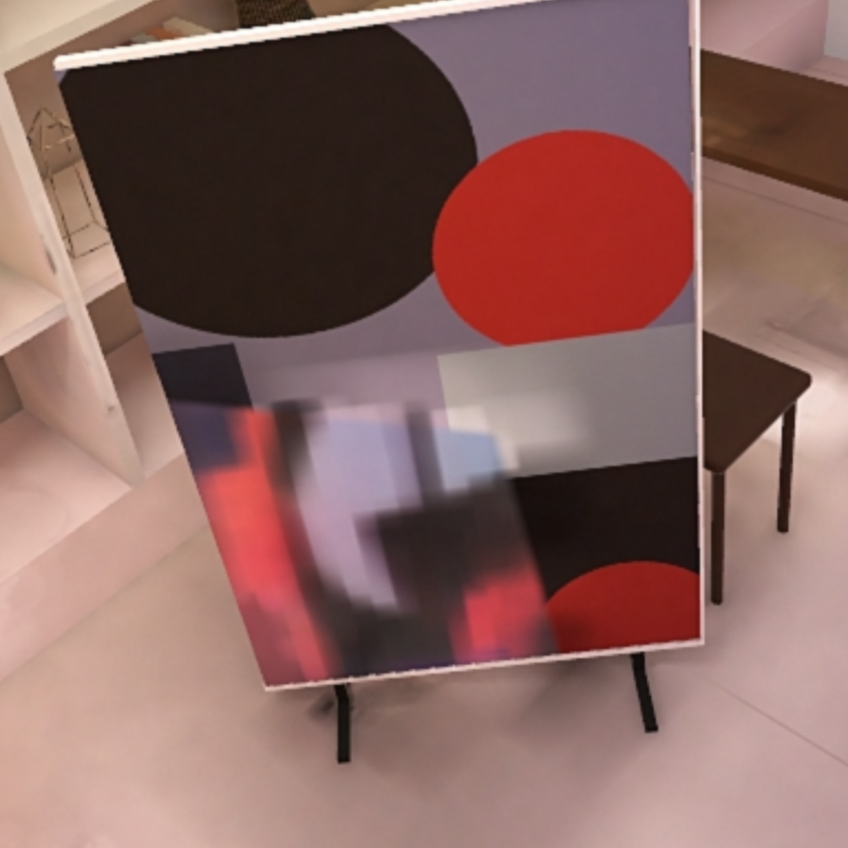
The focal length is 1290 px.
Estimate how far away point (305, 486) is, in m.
2.327
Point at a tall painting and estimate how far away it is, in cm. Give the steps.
Position in the image: (372, 480)
Endpoints: (174, 420), (701, 344)
Span in pixels = √((701 - 174)² + (420 - 344)²) = 532 px
True span ≈ 90.2 cm
Distance from the camera = focal length × true span / span in pixels = 1290 × 90.2 / 532 = 218.7 cm
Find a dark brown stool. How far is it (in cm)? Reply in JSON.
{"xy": [736, 378], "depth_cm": 267.1}
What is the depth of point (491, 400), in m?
2.214
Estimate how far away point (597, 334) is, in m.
2.133
